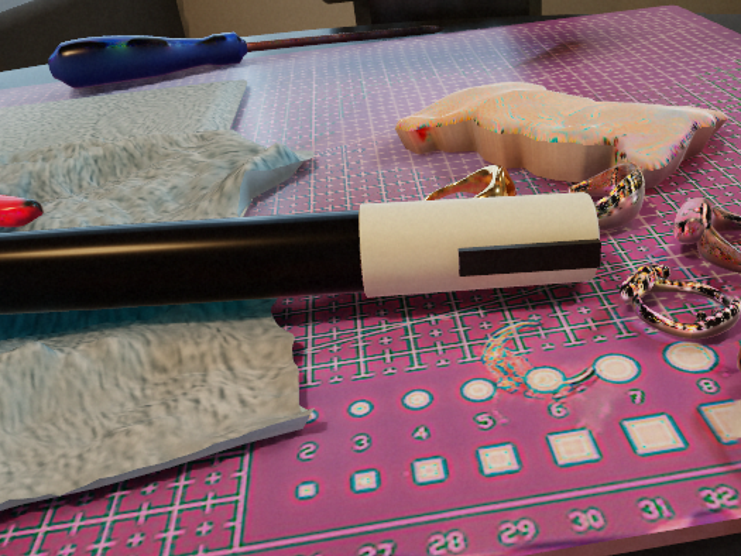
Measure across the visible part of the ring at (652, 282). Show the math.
Physical size ≈ 2.1 cm
Opposite edges: (626, 280), (728, 328)
Apparent size = √((728 − 626)² + (328 − 280)²) = 113 px
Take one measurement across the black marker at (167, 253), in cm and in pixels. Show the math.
Physical size ≈ 1.6 cm
Opposite edges: (166, 221), (171, 304)
Apparent size = √((171 − 166)² + (304 − 221)²) = 83 px
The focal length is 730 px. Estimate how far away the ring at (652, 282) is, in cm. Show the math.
Distance from the camera = focal length × physical size / apparent size = 730 × 2.1 / 113 = 13.6 cm
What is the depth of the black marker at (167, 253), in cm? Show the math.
Distance from the camera = focal length × physical size / apparent size = 730 × 1.6 / 83 = 14.1 cm
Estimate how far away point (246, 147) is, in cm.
22.0
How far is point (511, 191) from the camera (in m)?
0.179
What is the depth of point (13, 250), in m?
0.142
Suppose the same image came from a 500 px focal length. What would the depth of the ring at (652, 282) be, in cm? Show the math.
Distance from the camera = focal length × physical size / apparent size = 500 × 2.1 / 113 = 9.3 cm
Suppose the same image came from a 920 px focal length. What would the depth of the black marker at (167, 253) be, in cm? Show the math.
Distance from the camera = focal length × physical size / apparent size = 920 × 1.6 / 83 = 17.7 cm
